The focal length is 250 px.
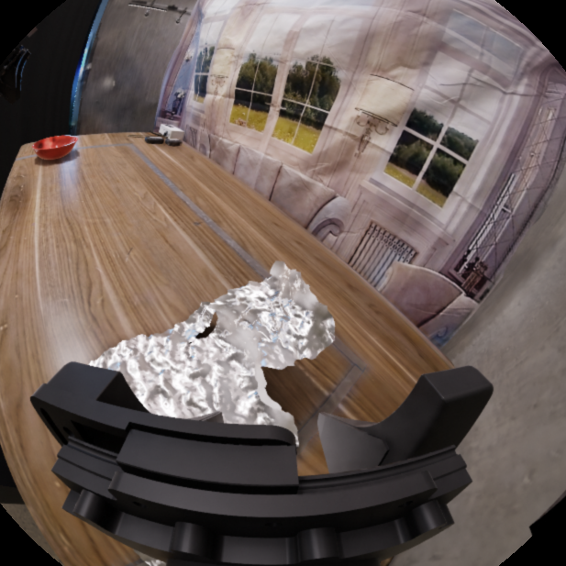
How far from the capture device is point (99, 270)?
301 millimetres

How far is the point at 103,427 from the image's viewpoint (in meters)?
0.03

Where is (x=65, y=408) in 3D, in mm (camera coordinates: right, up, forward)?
(-42, -24, 30)

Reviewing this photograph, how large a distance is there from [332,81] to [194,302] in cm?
61.6

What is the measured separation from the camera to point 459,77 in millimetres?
308

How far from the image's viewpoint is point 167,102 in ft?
2.93

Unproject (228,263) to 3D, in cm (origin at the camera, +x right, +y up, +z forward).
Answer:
(-9.7, 3.5, 43.3)

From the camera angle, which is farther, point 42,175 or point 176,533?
point 42,175

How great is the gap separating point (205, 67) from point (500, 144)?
991mm

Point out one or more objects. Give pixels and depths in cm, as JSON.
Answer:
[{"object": "red bowl", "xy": [56, 144], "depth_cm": 48.0}]

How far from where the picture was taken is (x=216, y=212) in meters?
0.55

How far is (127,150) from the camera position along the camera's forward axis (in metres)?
0.65

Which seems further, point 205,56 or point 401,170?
point 205,56

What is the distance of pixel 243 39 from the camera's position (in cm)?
50.4

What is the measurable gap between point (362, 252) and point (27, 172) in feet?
3.24

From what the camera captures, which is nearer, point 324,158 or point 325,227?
point 324,158

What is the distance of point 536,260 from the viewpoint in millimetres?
398

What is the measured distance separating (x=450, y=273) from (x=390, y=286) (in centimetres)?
16.5
